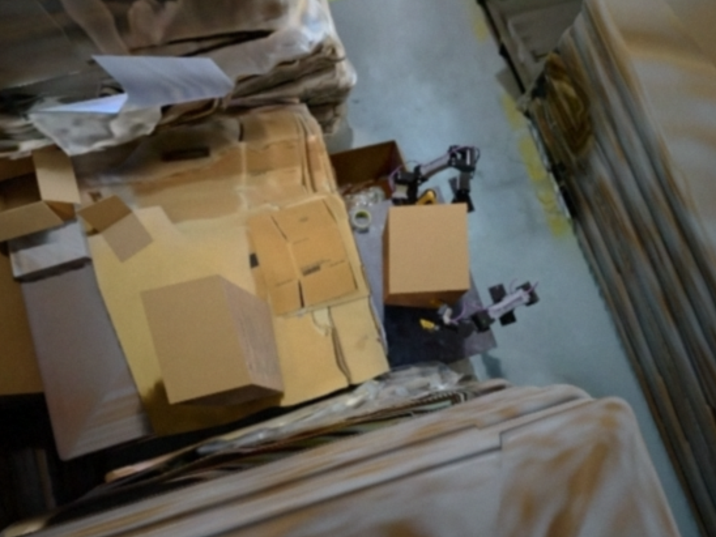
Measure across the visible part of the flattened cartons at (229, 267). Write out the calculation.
Physical span: about 139.9 cm
Edge pixels: (189, 127), (269, 407)
Span in the image = sqrt((269 - 189)^2 + (407 - 127)^2) = 291 px
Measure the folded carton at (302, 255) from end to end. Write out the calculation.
Physical span: about 47.6 cm
Edge pixels: (288, 208), (317, 303)
Span in the image = sqrt((317 - 288)^2 + (303 - 208)^2) = 99 px
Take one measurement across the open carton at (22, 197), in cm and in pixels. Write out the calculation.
Physical span: about 31.7 cm
Edge pixels: (15, 159), (30, 232)
Span in the image = sqrt((30 - 15)^2 + (232 - 159)^2) = 75 px
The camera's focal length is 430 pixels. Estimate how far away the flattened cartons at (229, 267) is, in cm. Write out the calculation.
Depth = focal length * physical span / span in the image = 430 * 139.9 / 291 = 206.7 cm
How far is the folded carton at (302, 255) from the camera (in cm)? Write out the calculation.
Depth = focal length * physical span / span in the image = 430 * 47.6 / 99 = 206.7 cm
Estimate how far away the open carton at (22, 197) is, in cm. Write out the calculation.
Depth = focal length * physical span / span in the image = 430 * 31.7 / 75 = 181.7 cm
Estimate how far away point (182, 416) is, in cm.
186.5
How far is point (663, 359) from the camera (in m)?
2.56
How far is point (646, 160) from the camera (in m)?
2.22
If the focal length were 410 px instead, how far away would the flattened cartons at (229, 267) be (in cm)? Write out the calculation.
Depth = focal length * physical span / span in the image = 410 * 139.9 / 291 = 197.1 cm
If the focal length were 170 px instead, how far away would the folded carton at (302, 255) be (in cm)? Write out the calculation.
Depth = focal length * physical span / span in the image = 170 * 47.6 / 99 = 81.7 cm
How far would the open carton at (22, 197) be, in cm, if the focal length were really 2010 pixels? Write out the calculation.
Depth = focal length * physical span / span in the image = 2010 * 31.7 / 75 = 849.6 cm
